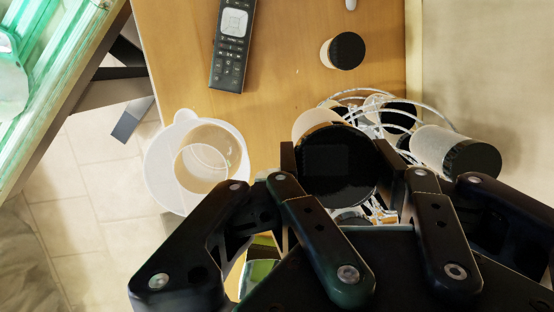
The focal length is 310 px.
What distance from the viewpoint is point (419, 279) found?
79 millimetres

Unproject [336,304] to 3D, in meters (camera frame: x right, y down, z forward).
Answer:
(0.014, 0.035, 0.072)

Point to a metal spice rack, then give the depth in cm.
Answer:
[367, 124], 48.3 cm

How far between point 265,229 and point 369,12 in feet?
1.376

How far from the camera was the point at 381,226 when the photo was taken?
93 millimetres

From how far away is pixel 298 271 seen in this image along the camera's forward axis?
8.3 cm

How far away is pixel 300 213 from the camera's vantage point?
95mm

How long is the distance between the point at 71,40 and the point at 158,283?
1.896 feet

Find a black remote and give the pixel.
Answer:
(234, 58)

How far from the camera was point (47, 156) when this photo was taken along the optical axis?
1.421 meters

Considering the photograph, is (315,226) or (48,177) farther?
(48,177)

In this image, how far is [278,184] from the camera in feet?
0.390

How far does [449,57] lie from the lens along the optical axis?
1.182ft

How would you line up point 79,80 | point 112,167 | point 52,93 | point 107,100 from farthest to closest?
point 112,167 > point 107,100 > point 79,80 > point 52,93

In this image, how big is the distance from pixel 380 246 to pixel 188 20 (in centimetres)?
44.6

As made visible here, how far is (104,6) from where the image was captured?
20.28 inches

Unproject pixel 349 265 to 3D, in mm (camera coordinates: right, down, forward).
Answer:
(18, 27, 77)

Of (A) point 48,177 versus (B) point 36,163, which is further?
(A) point 48,177

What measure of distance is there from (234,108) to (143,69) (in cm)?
65.6
